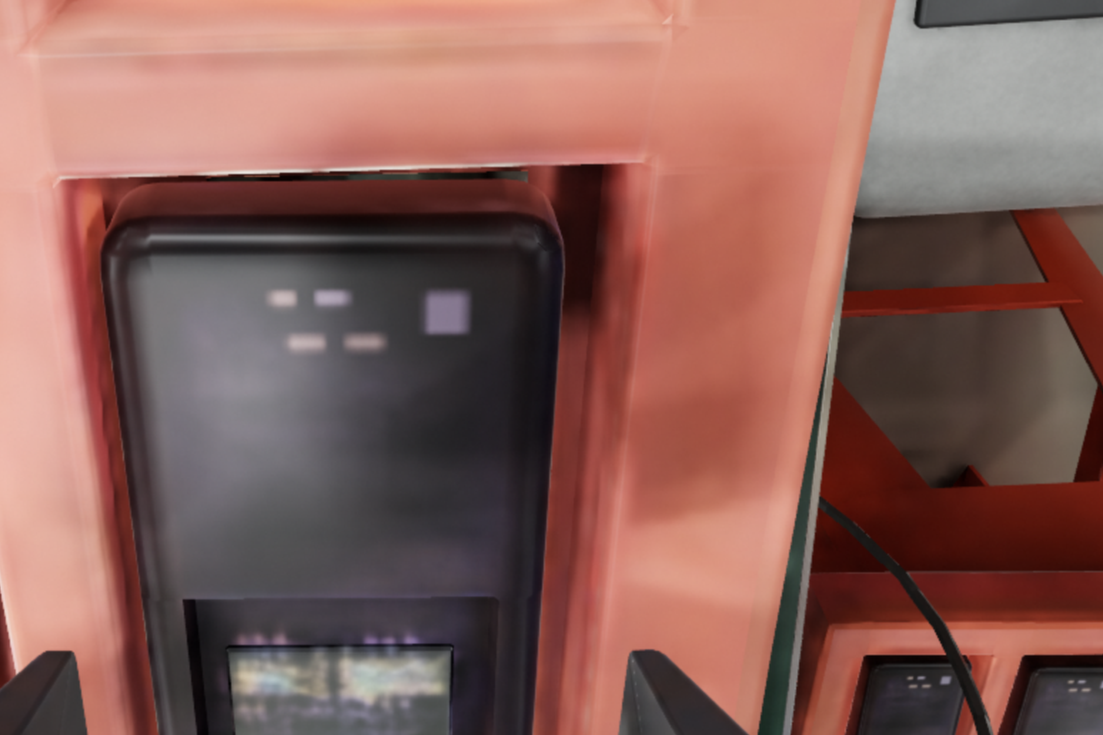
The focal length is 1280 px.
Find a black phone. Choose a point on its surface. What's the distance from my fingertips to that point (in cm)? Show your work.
Where the fingertips would meet: at (352, 698), depth ≈ 12.5 cm
Black phone: at (270, 371), depth ≈ 13.3 cm
Forward = object depth − fingertip depth = 13.3 − 12.5 = 0.8 cm
Right of the fingertips ≈ -0.9 cm
Down from the fingertips ≈ -3.2 cm
Straight-line distance = √(forward² + right² + down²) = √(0.8² + (-0.9)² + (-3.2)²) = 3.4 cm
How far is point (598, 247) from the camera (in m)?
0.14
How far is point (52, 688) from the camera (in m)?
0.11
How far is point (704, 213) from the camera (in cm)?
12.5
